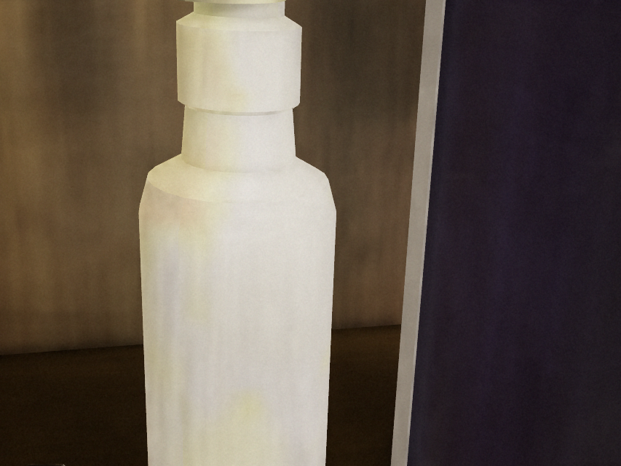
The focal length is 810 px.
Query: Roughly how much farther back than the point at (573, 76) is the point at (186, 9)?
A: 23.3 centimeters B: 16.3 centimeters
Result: B
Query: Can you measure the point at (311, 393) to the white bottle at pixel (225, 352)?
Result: 2.4 centimeters
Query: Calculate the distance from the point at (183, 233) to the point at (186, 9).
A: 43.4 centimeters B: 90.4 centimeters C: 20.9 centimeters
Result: C
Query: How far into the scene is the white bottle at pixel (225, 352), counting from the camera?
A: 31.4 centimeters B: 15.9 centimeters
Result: B
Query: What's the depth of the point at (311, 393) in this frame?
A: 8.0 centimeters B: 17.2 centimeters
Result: B
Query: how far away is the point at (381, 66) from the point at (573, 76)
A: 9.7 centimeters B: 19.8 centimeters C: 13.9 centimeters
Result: B
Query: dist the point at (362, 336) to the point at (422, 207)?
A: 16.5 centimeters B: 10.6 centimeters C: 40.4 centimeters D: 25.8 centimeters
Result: A
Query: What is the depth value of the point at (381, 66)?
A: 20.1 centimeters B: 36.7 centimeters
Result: B
